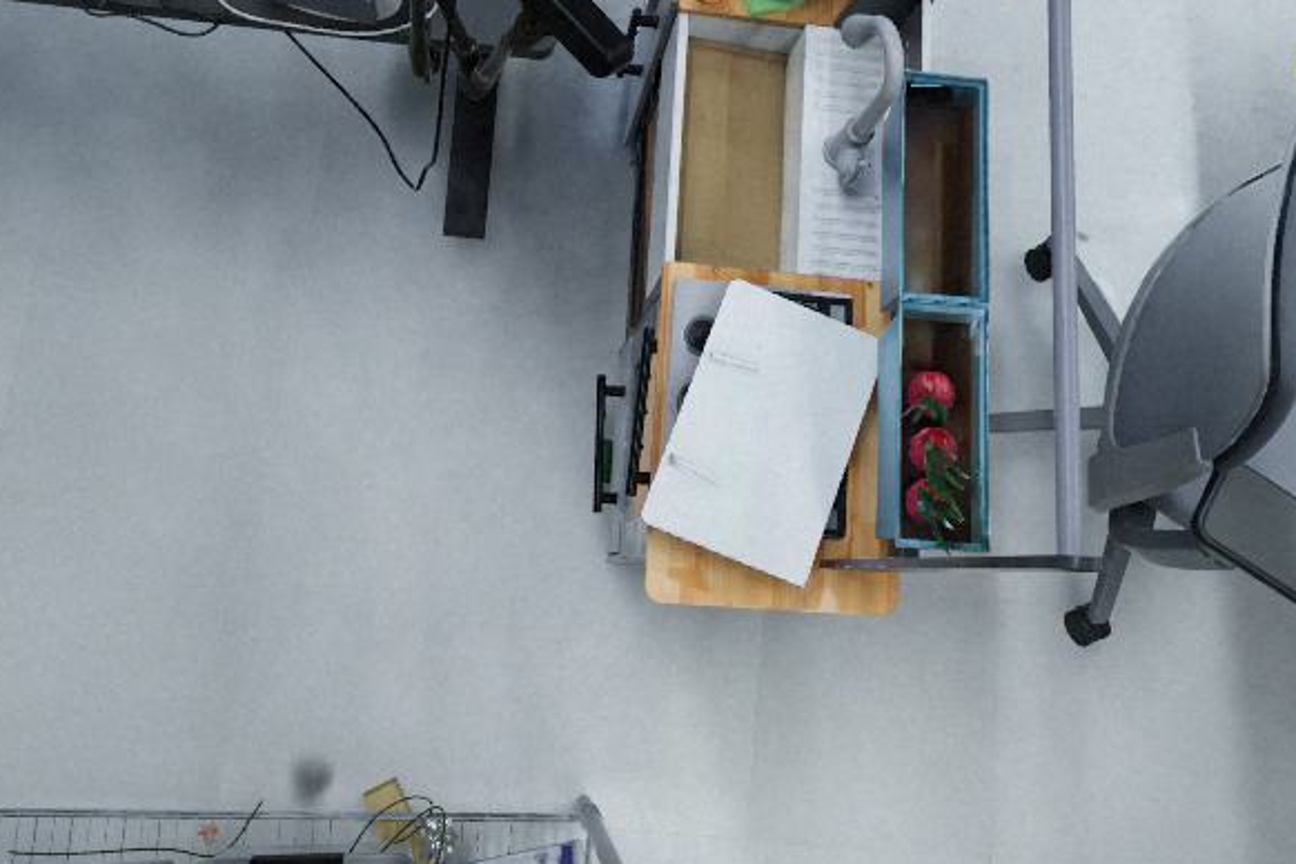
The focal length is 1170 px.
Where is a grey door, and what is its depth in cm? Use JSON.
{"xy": [658, 30], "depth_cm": 161.4}
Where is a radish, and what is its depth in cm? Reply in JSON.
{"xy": [925, 446], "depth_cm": 121.3}
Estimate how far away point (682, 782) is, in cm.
182.8
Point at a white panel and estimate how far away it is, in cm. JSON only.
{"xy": [729, 442], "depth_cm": 131.0}
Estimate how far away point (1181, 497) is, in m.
1.54
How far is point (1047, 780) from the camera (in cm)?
191.8
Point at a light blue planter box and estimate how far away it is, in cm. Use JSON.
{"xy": [931, 168], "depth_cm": 134.9}
